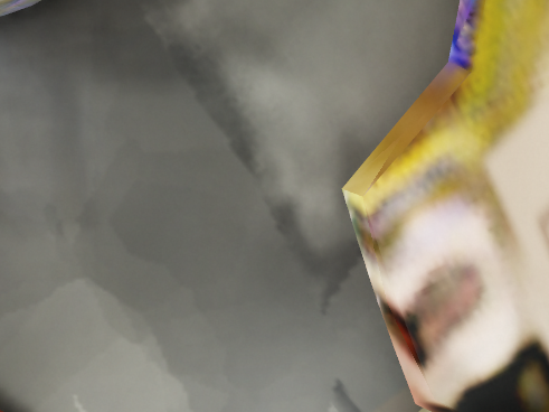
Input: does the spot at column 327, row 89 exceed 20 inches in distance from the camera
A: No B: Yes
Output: A
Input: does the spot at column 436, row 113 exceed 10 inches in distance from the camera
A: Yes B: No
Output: B
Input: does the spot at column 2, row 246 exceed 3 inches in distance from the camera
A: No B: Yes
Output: B
